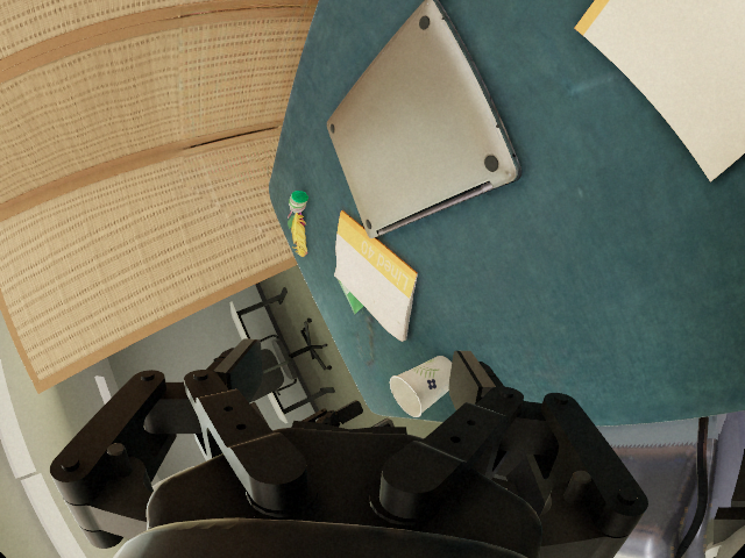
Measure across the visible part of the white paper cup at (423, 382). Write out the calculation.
Physical span: about 5.8 cm
Endpoints: (416, 366), (433, 403)
Span in the image = sqrt((433 - 416)^2 + (403 - 366)^2) = 41 px
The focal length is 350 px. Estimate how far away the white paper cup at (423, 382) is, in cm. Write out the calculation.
Distance = focal length * physical span / span in the image = 350 * 5.8 / 41 = 49.5 cm
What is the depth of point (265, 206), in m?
1.10
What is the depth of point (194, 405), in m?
0.09
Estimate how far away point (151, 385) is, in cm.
9.1
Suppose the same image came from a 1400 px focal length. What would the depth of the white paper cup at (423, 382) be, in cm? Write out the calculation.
Distance = focal length * physical span / span in the image = 1400 * 5.8 / 41 = 198.0 cm
